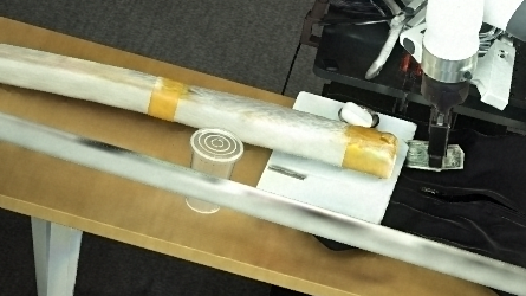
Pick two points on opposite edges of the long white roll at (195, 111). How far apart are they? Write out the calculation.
True size ≈ 6.3 cm
Opposite edges: (192, 126), (201, 87)
Size in pixels = √((201 - 192)² + (126 - 87)²) = 40 px
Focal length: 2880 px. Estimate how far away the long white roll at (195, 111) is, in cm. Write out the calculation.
Distance from the camera = focal length · true size / size in pixels = 2880 · 6.3 / 40 = 453.6 cm
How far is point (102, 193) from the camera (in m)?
4.398
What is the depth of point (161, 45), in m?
5.999
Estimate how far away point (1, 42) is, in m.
4.663
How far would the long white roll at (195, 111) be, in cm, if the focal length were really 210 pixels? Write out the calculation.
Distance from the camera = focal length · true size / size in pixels = 210 · 6.3 / 40 = 33.1 cm
